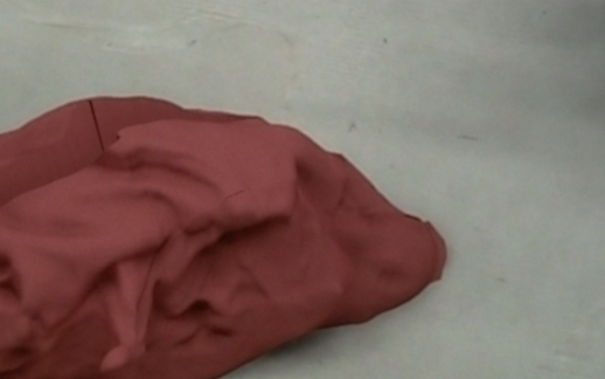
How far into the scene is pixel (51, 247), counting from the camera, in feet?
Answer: 6.2 ft from the camera.
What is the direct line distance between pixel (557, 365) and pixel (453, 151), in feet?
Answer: Looks like 0.5 ft.
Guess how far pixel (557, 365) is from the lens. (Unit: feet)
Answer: Pixel (557, 365) sits about 6.5 ft away.
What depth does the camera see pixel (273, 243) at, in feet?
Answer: Looks like 6.4 ft.
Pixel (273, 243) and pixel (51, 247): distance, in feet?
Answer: About 0.4 ft.
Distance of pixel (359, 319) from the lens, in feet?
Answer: Somewhere near 6.6 ft.
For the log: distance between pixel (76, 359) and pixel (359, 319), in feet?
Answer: That's roughly 0.5 ft.
